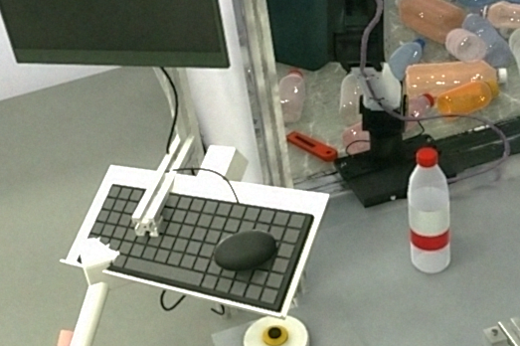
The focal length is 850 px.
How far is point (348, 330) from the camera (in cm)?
130.2
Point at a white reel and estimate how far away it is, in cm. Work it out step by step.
Position in the image: (276, 337)
Opposite edges: (243, 344), (309, 340)
Size in the image = sqrt((309 - 243)**2 + (344 - 340)**2) = 66 px
Physical size ~ 10.0 cm
Distance = focal length * physical size / size in the image = 850 * 10.0 / 66 = 128.8 cm
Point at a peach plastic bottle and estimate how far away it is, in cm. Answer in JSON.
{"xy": [513, 15], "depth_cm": 189.8}
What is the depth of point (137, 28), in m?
0.992
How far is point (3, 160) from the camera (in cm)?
193.7
